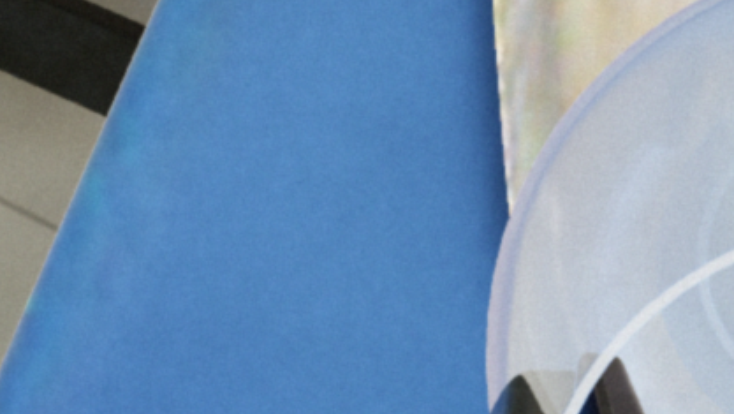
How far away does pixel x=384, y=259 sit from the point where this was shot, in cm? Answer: 30.9 cm
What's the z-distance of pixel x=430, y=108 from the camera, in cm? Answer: 29.8 cm
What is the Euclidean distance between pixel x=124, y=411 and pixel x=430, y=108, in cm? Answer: 9.7 cm
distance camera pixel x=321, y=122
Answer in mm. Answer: 304 mm
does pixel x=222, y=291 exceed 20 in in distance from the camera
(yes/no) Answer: no
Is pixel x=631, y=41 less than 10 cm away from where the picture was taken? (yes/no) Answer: no
